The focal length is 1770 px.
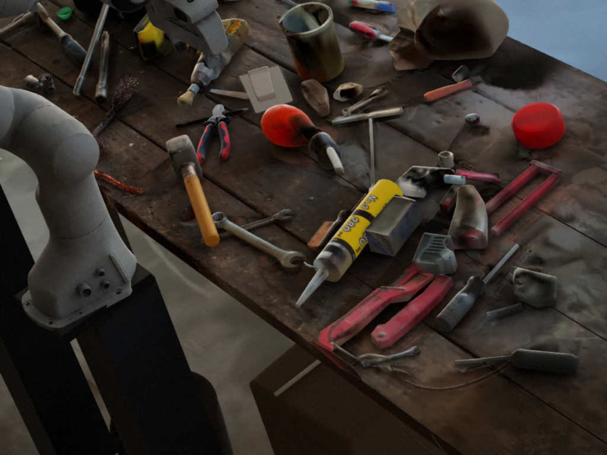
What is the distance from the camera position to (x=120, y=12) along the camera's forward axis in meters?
3.92

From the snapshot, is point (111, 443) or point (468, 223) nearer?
point (468, 223)

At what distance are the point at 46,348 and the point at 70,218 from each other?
951 mm

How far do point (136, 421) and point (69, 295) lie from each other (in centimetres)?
34.8

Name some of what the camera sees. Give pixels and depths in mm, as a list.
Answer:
- metal extension bar (101, 93): 3696 mm
- cup (319, 28): 3497 mm
- yellow handled grey hammer (184, 150): 3368 mm

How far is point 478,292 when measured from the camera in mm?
2992

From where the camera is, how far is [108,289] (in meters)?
3.21

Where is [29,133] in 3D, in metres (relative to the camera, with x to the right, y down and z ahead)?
(-0.463, -0.159, 2.991)

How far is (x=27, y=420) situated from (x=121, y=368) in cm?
96.7

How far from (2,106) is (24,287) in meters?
1.02

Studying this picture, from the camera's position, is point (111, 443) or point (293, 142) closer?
point (293, 142)

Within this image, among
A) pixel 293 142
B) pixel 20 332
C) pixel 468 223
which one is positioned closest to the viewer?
pixel 468 223

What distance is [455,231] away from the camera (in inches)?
122.44

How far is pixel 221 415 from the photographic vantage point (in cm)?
397.4

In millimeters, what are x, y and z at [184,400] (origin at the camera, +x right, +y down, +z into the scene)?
(-232, 337, 3437)

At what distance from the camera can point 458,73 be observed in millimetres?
3476

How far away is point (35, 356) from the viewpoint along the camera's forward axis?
3.98 metres

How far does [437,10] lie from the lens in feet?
11.43
